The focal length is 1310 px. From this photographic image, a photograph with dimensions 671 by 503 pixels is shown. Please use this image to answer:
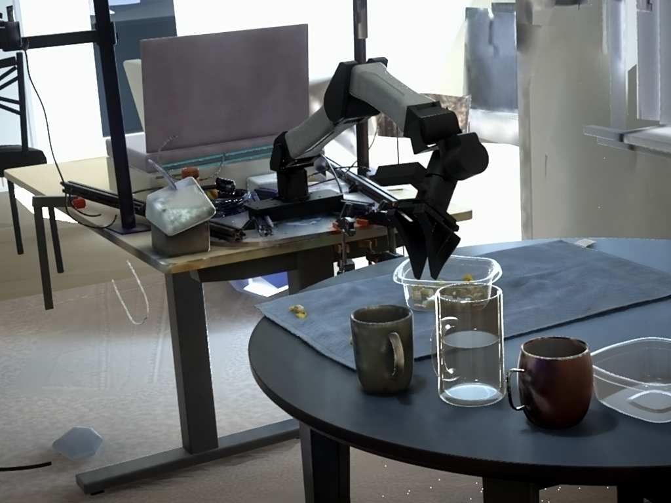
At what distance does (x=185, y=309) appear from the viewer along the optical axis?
131.61 inches

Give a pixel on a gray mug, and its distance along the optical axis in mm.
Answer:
[377, 337], 1783 mm

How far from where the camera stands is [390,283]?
2316 mm

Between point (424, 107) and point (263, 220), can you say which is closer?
point (424, 107)

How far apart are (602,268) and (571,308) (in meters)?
0.232

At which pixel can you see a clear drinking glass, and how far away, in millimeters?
[460,375], 1743 millimeters

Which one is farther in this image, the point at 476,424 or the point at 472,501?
the point at 472,501

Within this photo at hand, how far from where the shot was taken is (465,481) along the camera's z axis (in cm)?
326.7

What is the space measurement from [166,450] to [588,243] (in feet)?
4.788

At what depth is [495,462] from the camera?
1.586 meters

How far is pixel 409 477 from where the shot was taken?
331.2 centimetres

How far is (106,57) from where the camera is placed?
2596mm

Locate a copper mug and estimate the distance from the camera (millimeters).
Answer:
(562, 367), 1627 millimeters

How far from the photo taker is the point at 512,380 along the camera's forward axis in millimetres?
1839

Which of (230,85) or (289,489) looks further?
(289,489)

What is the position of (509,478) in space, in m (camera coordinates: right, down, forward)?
(0.212, 0.277, 1.593)

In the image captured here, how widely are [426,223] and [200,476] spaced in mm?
1542

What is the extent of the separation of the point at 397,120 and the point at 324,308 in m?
0.341

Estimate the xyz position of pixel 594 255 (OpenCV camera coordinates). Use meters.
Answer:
(0.478, 0.007, 2.414)

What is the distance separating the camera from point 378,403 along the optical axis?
1.786 m
